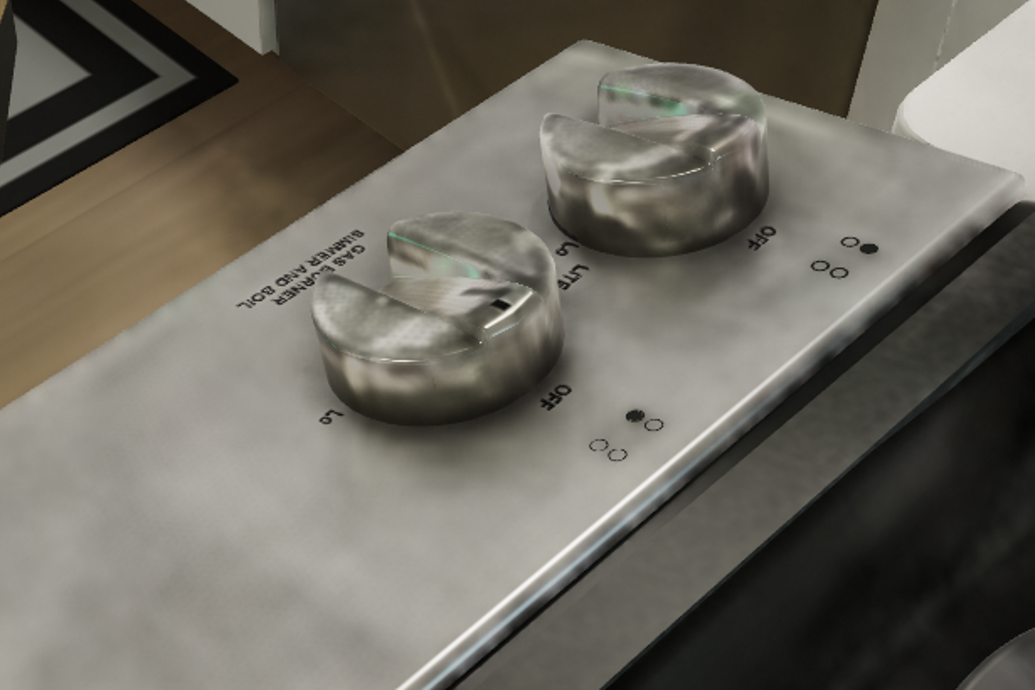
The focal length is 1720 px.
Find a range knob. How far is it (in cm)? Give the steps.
Position in the image: (689, 150)
Opposite edges: (543, 168), (767, 152)
Size in the image = √((767 - 543)² + (168 - 152)²) = 225 px
True size ≈ 4.9 cm
Depth = focal length × true size / size in the image = 1720 × 4.9 / 225 = 37.5 cm
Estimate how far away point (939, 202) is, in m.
0.377
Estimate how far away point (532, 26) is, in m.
1.347
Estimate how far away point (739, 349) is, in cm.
34.9
